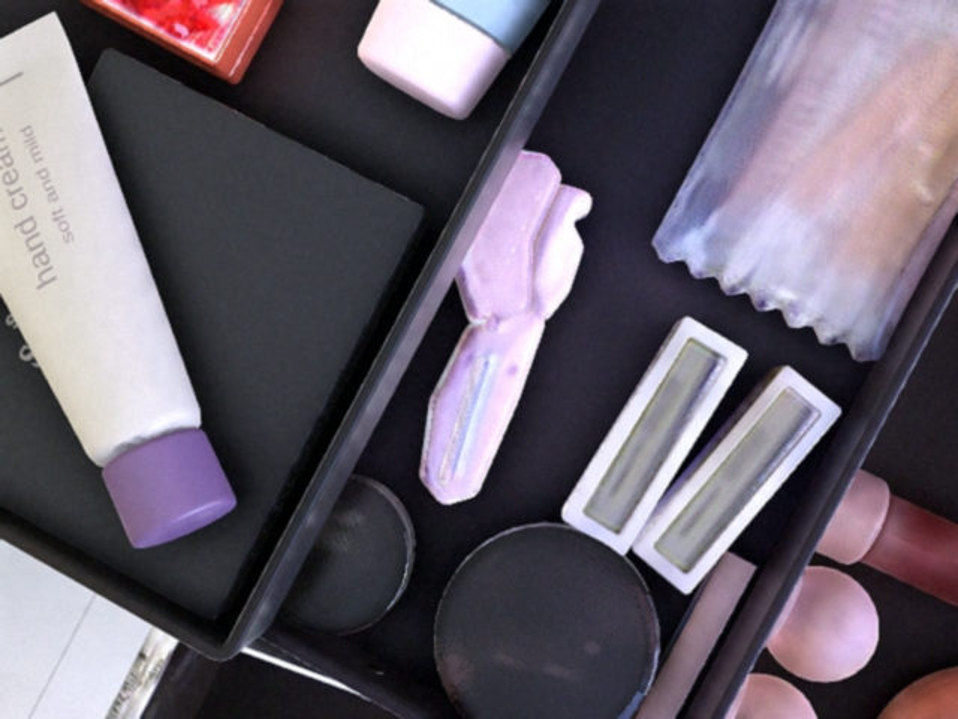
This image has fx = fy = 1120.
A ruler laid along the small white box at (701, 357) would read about 6.4 cm.
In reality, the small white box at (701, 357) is 2.1 cm wide.
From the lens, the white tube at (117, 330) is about 26.5 cm away.
